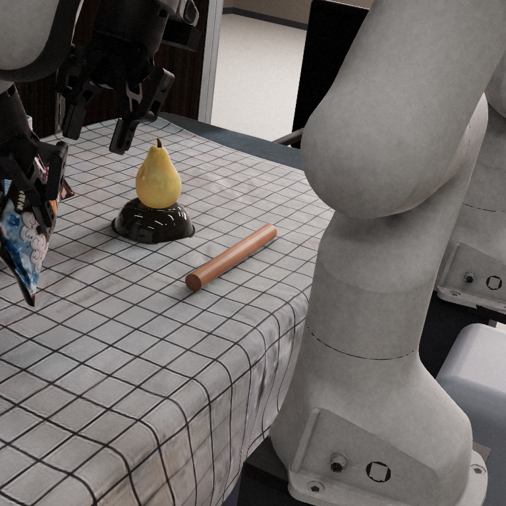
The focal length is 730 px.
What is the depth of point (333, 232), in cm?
65.6
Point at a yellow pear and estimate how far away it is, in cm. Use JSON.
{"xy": [159, 184], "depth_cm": 111.2}
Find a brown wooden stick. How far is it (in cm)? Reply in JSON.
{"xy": [232, 253], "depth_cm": 108.4}
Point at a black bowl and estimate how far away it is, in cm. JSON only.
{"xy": [134, 219], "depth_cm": 112.4}
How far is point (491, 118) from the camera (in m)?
1.083
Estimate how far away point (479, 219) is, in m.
1.082
